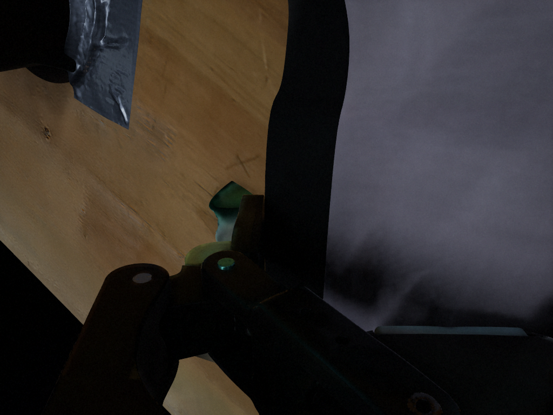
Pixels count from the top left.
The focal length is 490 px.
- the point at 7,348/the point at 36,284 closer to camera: the point at 7,348
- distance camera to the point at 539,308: 0.101 metres
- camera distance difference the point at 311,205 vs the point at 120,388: 0.056 metres
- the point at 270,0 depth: 0.216 metres
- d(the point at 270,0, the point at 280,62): 0.026 metres
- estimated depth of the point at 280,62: 0.224 metres
